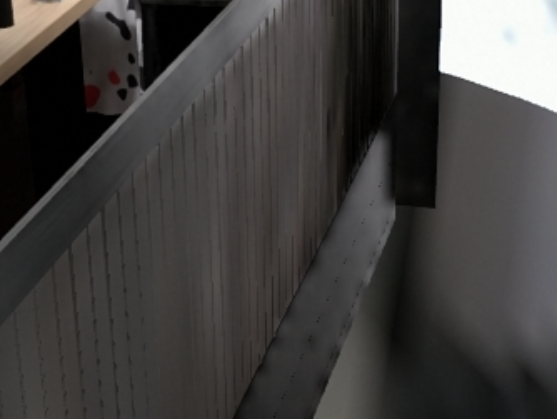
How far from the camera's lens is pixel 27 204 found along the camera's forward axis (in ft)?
8.423

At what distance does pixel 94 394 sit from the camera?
1453mm

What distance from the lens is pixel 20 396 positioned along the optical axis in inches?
49.75

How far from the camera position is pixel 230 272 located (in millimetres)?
1945

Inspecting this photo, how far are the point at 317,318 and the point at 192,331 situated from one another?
80.9cm

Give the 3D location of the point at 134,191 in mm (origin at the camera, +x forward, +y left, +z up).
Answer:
(1508, 163, 21)

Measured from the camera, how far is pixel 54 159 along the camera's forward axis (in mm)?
2753

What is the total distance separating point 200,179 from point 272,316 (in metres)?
0.523

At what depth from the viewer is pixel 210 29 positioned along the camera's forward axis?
170.0 cm

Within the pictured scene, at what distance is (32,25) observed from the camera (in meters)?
1.912

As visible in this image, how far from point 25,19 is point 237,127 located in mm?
353

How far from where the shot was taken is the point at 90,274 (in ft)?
4.617

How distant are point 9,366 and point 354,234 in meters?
1.687

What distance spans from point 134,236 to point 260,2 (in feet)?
1.706

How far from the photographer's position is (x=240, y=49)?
1.880m

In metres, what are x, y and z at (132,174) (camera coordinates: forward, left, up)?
(1.499, 0.163, 0.039)

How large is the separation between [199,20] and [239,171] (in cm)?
68.0

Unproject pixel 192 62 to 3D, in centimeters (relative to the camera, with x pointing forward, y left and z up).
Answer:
(163.2, 10.5, 17.9)
